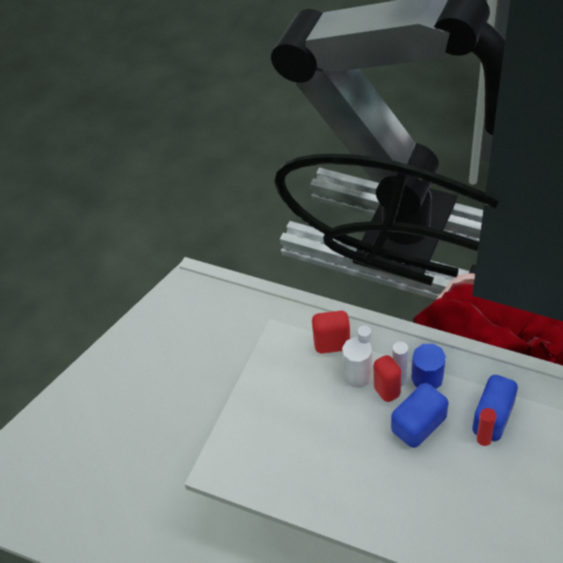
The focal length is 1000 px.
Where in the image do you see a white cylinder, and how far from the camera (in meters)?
(355, 368), 0.532 meters

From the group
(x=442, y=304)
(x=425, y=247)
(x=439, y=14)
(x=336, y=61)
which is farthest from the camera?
(x=425, y=247)

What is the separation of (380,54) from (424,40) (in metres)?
0.049

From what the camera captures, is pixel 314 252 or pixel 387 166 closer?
pixel 387 166

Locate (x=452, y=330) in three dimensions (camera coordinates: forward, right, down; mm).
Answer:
(764, 130, 37)

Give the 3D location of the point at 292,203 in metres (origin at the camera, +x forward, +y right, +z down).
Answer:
(0.513, 0.006, -0.040)

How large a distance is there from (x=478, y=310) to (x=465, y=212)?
0.395 m

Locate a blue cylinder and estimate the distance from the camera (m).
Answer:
(425,366), 0.527 m

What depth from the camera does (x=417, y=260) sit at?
1.672ft

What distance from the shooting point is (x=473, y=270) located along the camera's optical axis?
1079 mm

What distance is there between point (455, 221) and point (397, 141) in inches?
5.98

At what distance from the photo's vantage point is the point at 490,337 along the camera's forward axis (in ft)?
2.466

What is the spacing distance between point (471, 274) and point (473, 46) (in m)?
0.201

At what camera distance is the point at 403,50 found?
907 mm

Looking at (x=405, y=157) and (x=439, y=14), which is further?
(x=405, y=157)

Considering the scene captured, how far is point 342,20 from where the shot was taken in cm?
94.1

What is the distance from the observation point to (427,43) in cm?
88.9

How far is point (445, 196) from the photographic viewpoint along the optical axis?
1151mm

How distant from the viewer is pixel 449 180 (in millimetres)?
456
